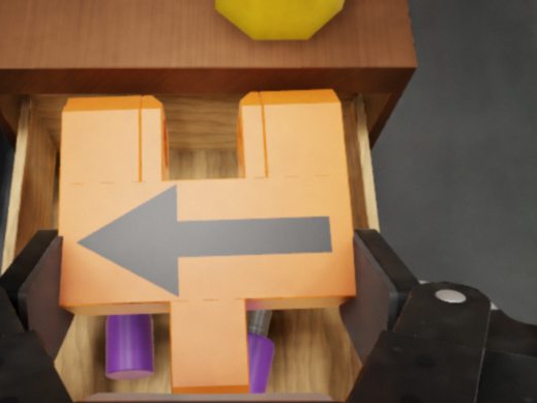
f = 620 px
1. camera image wise should i go up or down to be aiming at the purple cylinder at (x=129, y=361)
Answer in a sentence.
Going by the hand-eye camera, the hand must shift toward the purple cylinder at (x=129, y=361) down.
2. Should you shift left or right to be lined up with the purple cylinder at (x=129, y=361)? Answer in a sentence.
Relative to the end effector, the purple cylinder at (x=129, y=361) falls on the left.
3. How far does the camera sit from the purple cylinder at (x=129, y=361)? Give it in cm. Answer in a sentence.
The distance from the camera to the purple cylinder at (x=129, y=361) comes out to 17.6 cm.
